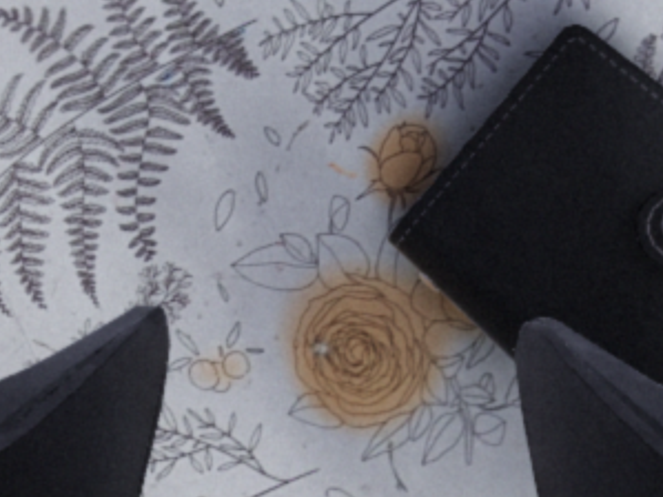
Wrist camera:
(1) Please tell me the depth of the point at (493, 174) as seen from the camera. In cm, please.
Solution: Approximately 21.5 cm
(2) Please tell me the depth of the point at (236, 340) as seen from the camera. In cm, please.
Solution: Approximately 25.5 cm
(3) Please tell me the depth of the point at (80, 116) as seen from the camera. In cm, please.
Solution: Approximately 26.0 cm
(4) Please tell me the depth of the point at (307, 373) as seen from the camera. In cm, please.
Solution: Approximately 25.1 cm
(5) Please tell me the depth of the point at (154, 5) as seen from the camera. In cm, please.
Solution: Approximately 25.2 cm
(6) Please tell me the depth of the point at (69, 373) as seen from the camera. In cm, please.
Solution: Approximately 10.7 cm
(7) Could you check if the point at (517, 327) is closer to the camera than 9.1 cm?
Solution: No
